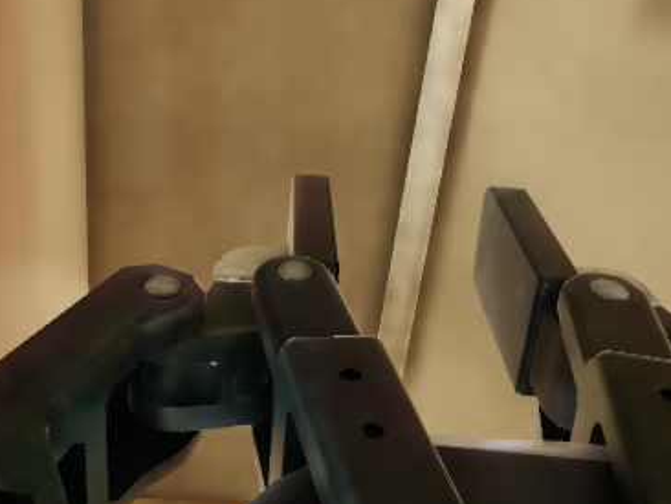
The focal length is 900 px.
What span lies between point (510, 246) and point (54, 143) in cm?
14.7

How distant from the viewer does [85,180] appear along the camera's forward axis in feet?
1.04

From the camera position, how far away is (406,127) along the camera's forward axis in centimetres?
32.5

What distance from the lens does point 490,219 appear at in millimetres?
168

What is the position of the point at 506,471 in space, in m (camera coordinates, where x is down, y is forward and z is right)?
(0.023, 0.102, 0.018)

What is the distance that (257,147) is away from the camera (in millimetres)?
321

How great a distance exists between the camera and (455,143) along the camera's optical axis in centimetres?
33.0

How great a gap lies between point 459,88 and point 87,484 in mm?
240

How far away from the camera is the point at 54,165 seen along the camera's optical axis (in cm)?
25.1

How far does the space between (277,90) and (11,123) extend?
0.13 metres

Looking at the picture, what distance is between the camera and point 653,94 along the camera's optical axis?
1.083 feet

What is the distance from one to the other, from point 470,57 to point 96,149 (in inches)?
5.35

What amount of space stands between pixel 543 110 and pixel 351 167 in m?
0.07

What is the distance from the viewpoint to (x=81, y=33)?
0.958 feet

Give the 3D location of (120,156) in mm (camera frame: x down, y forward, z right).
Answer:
(-34, 317, -77)

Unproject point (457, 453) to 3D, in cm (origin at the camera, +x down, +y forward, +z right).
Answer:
(2.2, 10.4, 1.3)

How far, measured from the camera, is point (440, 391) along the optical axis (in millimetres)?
379

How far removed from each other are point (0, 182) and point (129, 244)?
148mm
